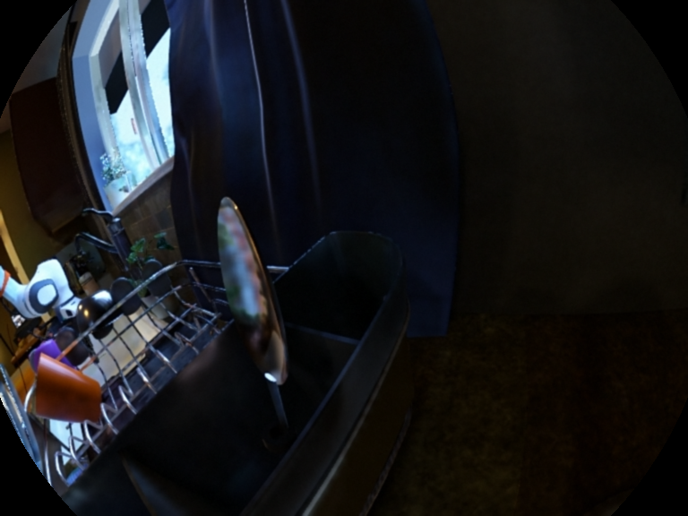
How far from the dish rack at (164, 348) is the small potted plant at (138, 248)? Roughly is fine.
About 19 centimetres.

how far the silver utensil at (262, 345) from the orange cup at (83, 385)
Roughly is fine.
About 29 centimetres.

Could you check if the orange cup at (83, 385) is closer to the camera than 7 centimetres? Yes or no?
No.

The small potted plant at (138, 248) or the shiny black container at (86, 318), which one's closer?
The shiny black container.

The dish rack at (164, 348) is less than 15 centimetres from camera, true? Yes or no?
No.

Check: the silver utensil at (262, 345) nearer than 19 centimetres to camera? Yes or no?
Yes.

